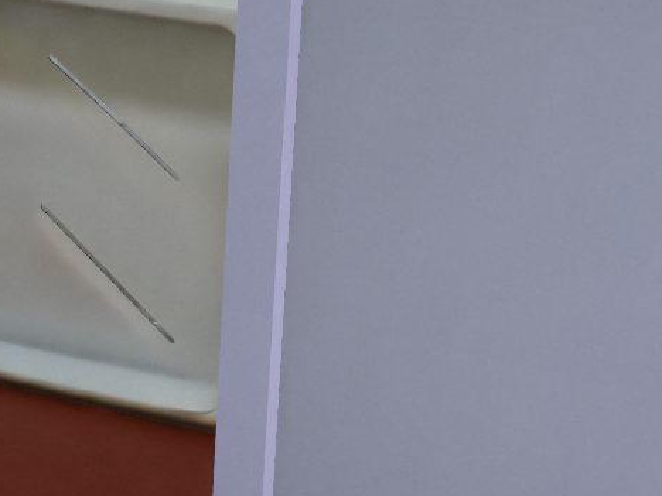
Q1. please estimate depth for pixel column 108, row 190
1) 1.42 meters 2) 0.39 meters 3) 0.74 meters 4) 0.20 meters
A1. 1

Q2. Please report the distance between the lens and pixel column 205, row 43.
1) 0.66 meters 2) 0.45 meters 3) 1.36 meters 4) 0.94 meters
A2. 3

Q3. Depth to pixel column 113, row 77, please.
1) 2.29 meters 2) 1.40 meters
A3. 2

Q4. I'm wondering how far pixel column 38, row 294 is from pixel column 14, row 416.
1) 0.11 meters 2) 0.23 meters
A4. 1

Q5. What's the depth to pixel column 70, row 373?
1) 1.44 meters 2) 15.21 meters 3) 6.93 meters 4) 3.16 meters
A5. 1

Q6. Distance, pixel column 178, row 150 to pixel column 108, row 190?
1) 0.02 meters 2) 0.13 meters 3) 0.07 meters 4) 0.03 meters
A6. 3

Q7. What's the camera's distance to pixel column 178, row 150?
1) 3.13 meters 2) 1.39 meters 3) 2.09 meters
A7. 2

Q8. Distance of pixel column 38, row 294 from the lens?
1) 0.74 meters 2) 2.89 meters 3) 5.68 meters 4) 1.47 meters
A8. 4

